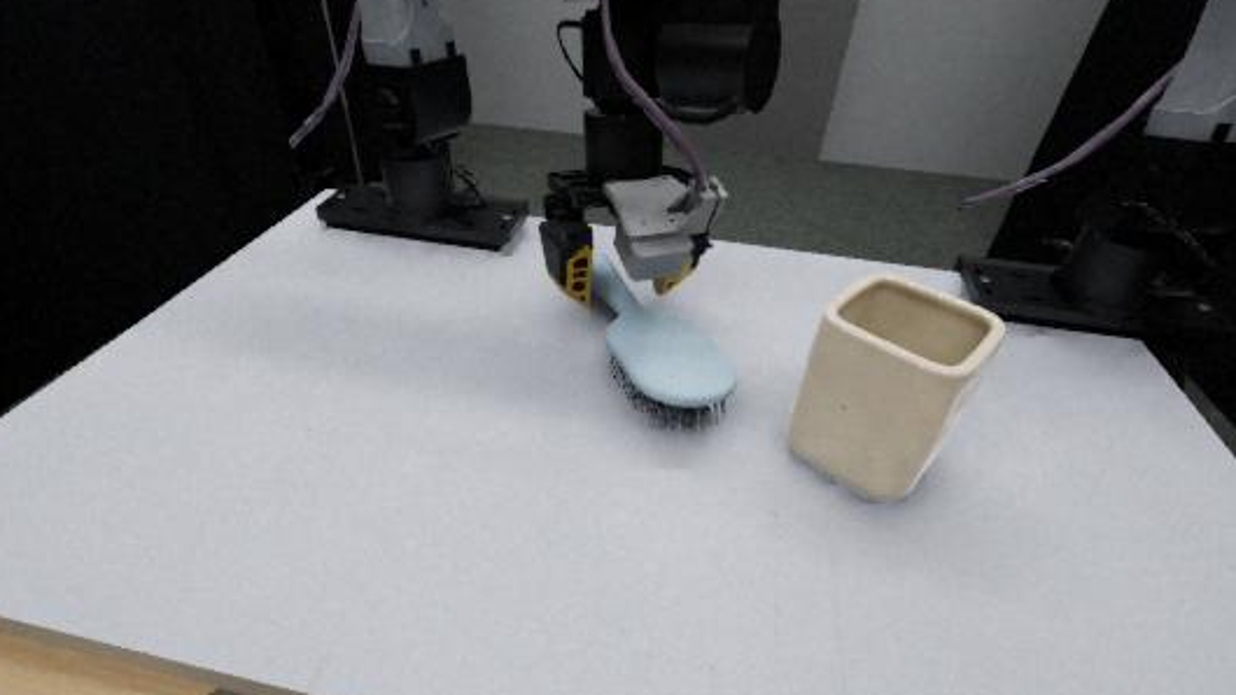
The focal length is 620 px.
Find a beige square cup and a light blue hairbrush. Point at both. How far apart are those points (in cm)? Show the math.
Beige square cup: pixel (917, 388), depth: about 31.3 cm
Light blue hairbrush: pixel (691, 371), depth: about 38.6 cm
Difference in the image plane: about 10.5 cm
Depth difference = 38.6 - 31.3 = 7.3 cm
Total distance = sqrt(difference in the image plane^2 + depth difference^2) = sqrt(10.5^2 + 7.3^2) = 12.8 cm
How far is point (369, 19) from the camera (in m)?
0.489
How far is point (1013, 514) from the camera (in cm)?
37.1
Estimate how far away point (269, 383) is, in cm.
43.3
